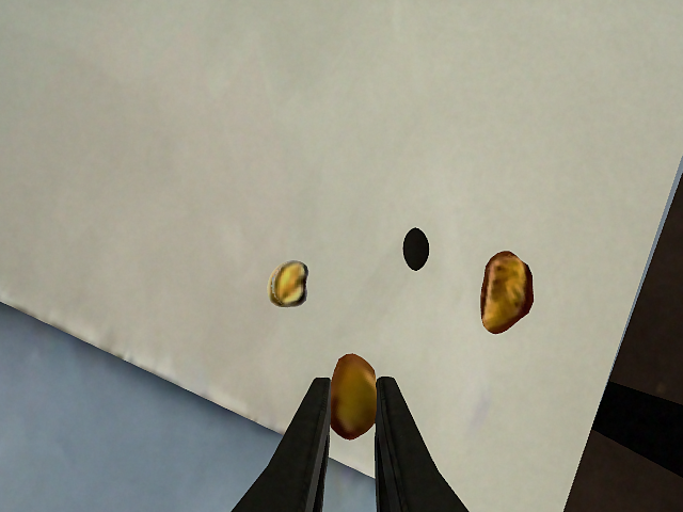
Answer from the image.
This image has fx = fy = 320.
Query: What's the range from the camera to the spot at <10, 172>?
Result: 0.148 meters
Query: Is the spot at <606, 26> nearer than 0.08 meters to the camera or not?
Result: No
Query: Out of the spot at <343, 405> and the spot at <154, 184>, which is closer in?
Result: The spot at <343, 405>
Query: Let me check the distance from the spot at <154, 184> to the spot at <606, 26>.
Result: 0.236 meters
